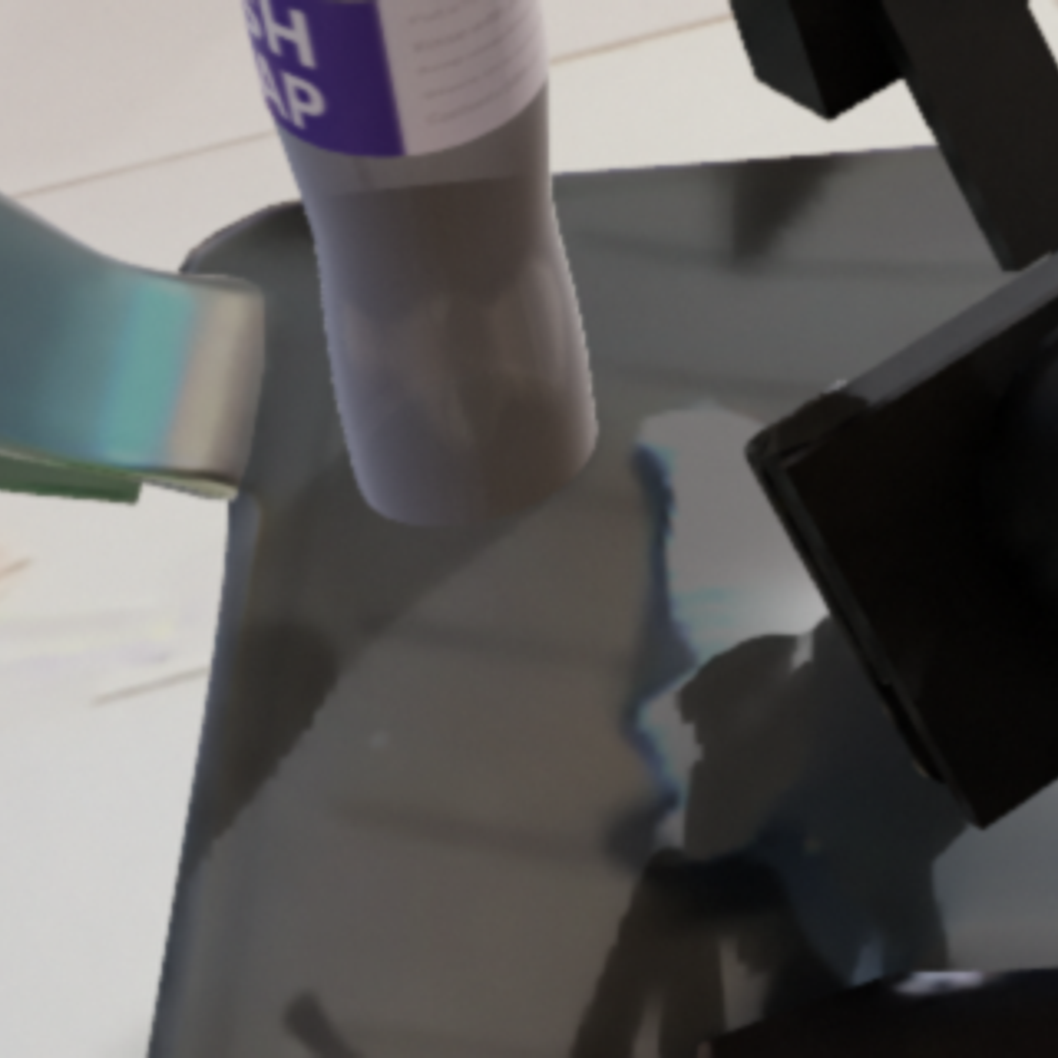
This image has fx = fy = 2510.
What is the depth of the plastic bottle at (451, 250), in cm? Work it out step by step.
Actual size: about 5.0 cm
Opposite edges: (317, 267), (557, 237)
Apparent size = sqrt((557 - 317)^2 + (267 - 237)^2) = 242 px
Depth = focal length * actual size / apparent size = 2510 * 5.0 / 242 = 51.9 cm
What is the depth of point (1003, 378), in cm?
38.1
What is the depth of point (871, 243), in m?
0.621
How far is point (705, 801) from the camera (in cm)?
50.2
